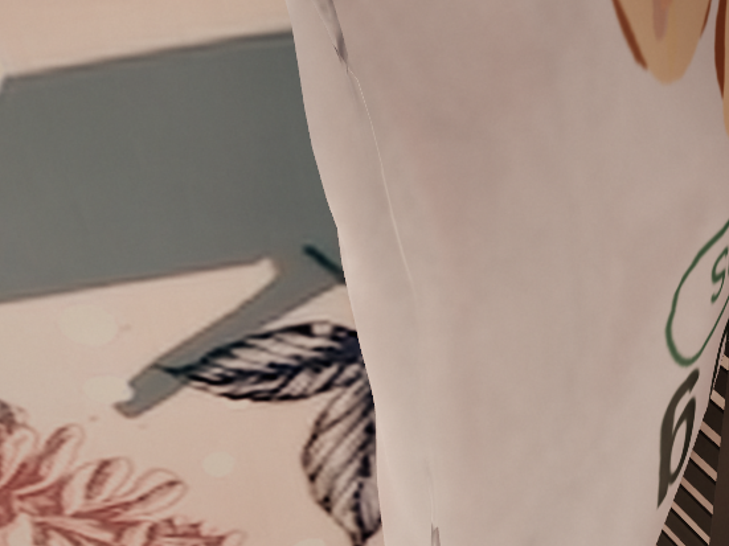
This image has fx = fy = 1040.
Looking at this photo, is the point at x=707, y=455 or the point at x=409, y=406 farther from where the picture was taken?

The point at x=707, y=455.

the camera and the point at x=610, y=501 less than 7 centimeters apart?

No.

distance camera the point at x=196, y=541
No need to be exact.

45 centimeters.

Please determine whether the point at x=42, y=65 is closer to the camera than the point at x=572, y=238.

No.

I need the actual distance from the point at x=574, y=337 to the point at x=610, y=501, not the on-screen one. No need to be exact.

3 centimeters.

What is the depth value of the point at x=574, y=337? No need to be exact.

10 centimeters.

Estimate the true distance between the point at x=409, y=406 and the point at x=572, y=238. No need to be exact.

2 centimeters.

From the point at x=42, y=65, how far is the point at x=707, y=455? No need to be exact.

22 centimeters.

